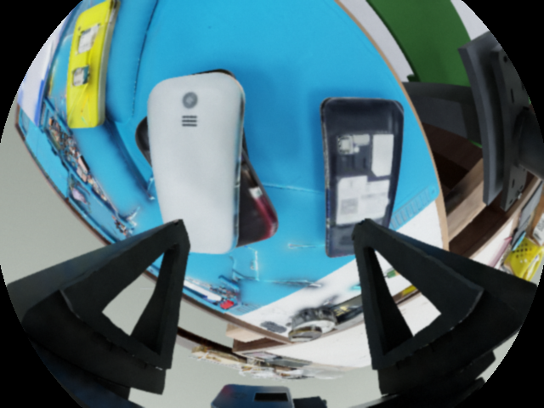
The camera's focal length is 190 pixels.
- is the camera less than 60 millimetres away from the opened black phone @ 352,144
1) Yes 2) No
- 2)
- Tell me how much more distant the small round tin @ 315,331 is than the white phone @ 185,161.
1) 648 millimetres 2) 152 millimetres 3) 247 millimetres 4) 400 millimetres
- 2)
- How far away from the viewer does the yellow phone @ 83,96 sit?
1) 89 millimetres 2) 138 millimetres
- 1)
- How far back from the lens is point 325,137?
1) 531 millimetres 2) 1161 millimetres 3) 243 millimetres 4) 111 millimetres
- 4)
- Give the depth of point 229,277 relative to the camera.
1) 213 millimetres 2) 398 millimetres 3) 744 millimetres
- 1)
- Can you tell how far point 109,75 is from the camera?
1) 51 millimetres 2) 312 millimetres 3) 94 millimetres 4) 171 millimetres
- 3)
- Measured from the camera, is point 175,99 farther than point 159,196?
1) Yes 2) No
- 2)
